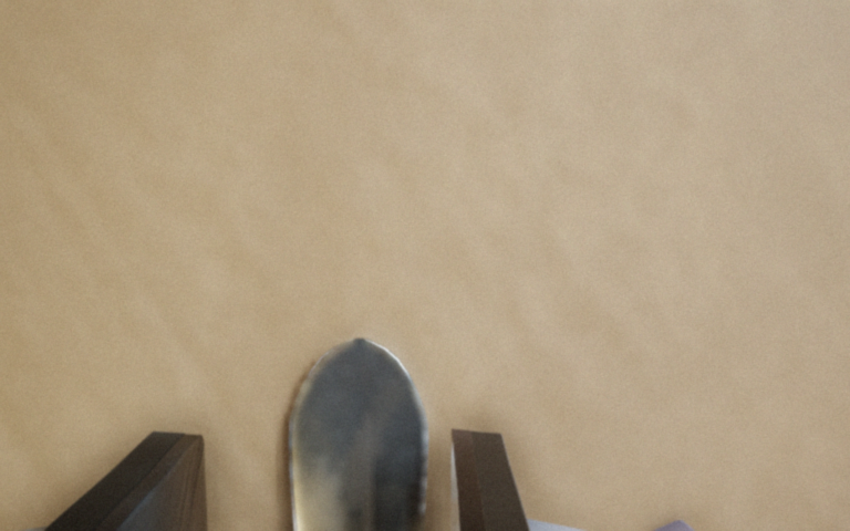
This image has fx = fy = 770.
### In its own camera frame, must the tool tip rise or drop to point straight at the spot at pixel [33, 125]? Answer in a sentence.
Per the wrist feed, pointing the jaws at the spot at pixel [33, 125] needs a move up.

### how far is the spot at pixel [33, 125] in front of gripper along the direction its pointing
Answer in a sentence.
The gripper's remaining advance to be level with the spot at pixel [33, 125] is 0.005 m.

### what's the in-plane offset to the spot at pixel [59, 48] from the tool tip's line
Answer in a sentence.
Before approaching the spot at pixel [59, 48], the arm must first move 0.039 m to the left and 0.064 m up.

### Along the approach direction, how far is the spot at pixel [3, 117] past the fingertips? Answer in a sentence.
The spot at pixel [3, 117] lies ahead of the gripper tips, along the gripper axis, by 0.005 m.

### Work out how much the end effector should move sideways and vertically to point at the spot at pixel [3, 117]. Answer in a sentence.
To center the spot at pixel [3, 117] on the tool axis, the gripper moves 0.047 m to the left and 0.054 m up.

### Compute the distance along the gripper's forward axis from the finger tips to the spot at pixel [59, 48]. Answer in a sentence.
The along-axis distance from the fingertips to the spot at pixel [59, 48] works out to 0.005 m.

